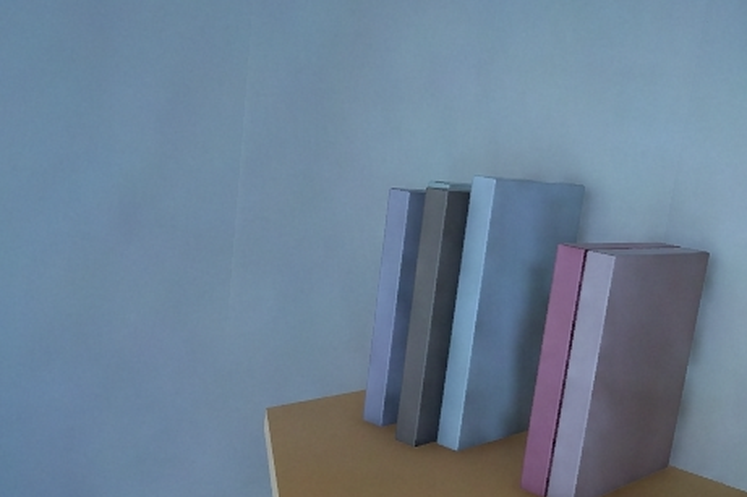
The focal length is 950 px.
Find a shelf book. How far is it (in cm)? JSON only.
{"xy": [623, 295], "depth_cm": 72.2}
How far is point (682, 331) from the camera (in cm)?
82.6
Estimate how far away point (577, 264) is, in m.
0.718
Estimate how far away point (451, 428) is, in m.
0.841
